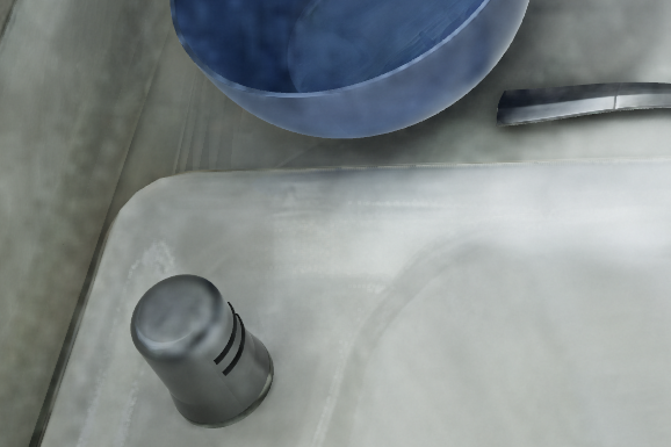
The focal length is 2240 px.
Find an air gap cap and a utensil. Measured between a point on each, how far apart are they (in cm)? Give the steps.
Air gap cap: pixel (182, 322), depth ~ 89.9 cm
Utensil: pixel (529, 101), depth ~ 97.6 cm
Offset across the image ~ 17.3 cm
Depth offset = 97.6 - 89.9 = 7.7 cm
Straight-line distance = sqrt(offset across the image**2 + depth offset**2) = sqrt(17.3**2 + 7.7**2) = 18.9 cm
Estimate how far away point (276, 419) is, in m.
0.920
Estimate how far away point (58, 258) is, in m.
1.029
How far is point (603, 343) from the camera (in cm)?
96.0
